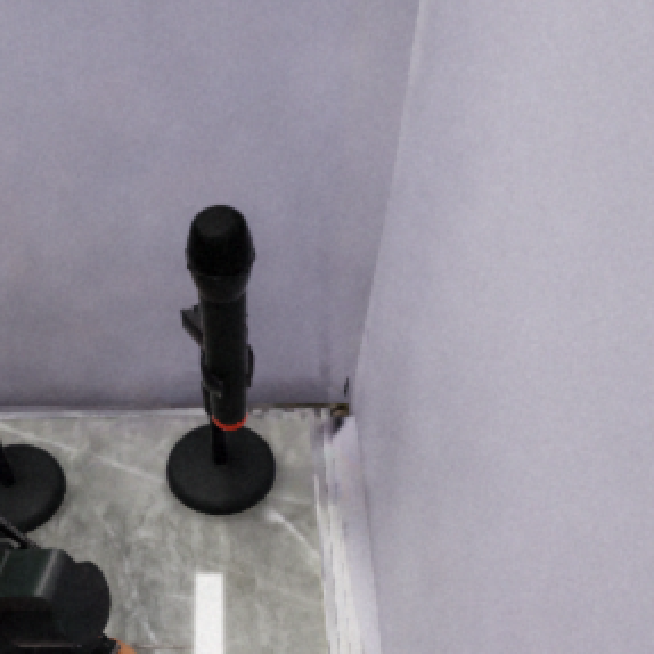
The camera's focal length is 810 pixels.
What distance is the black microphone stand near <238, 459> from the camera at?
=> 84.7 cm
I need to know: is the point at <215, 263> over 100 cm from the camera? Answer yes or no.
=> no
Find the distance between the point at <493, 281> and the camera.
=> 45.0 cm
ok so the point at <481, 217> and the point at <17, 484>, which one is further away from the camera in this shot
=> the point at <17, 484>
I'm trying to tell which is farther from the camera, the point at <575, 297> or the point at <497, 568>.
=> the point at <497, 568>
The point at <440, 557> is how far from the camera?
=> 53.2 cm
